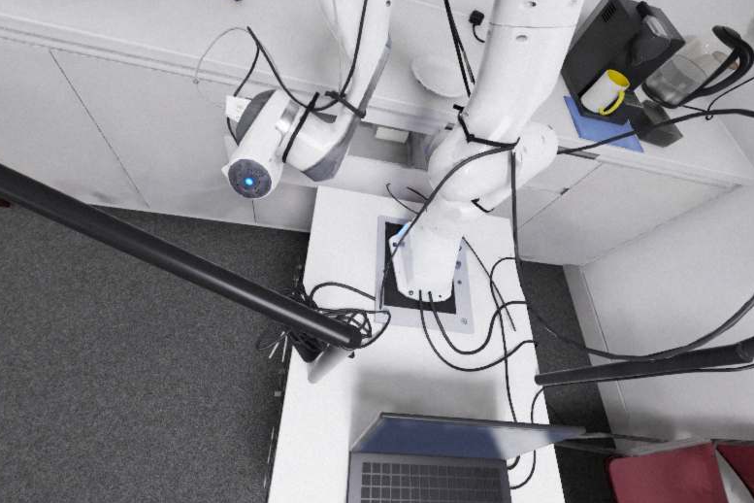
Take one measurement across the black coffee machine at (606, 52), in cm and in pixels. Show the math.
Physical size ≈ 28.0 cm
Edge pixels: (576, 32), (646, 79)
Apparent size = √((646 - 576)² + (79 - 32)²) = 84 px
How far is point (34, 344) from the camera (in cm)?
119.4
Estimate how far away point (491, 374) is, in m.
0.745
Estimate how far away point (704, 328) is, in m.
1.262
